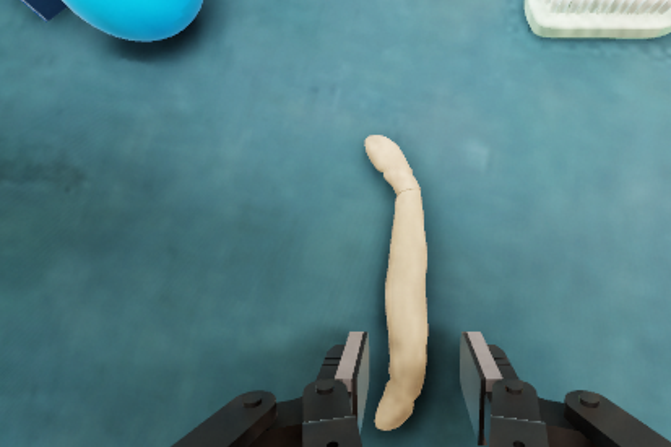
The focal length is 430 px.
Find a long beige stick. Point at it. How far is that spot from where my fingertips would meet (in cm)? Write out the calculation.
Where the fingertips would meet: at (415, 363), depth ≈ 15.9 cm
Long beige stick: at (398, 402), depth ≈ 16.8 cm
Forward = object depth − fingertip depth = 16.8 − 15.9 = 0.9 cm
Right of the fingertips ≈ -0.6 cm
Down from the fingertips ≈ 1.8 cm
Distance = √(forward² + right² + down²) = √(0.9² + (-0.6)² + 1.8²) = 2.1 cm
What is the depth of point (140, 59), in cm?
21.5
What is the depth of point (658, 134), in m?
0.20
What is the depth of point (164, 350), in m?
0.18
